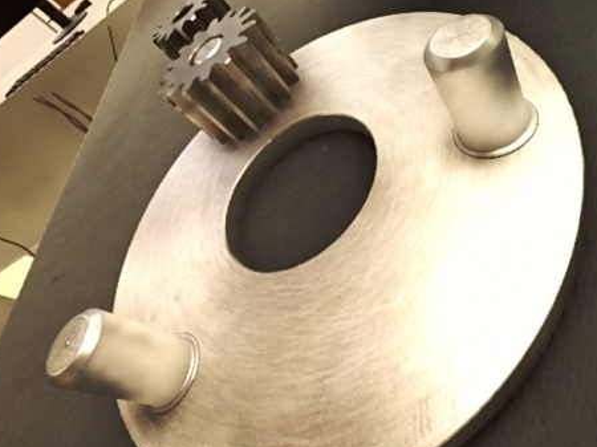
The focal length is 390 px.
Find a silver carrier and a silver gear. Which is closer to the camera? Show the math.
Silver carrier: pixel (499, 227), depth ≈ 7.2 cm
Silver gear: pixel (238, 88), depth ≈ 12.8 cm
Compare the depths: 7.2 < 12.8
Closer to the camera: silver carrier
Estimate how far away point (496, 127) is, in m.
0.08
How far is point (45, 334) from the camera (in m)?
0.15
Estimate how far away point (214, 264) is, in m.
0.11
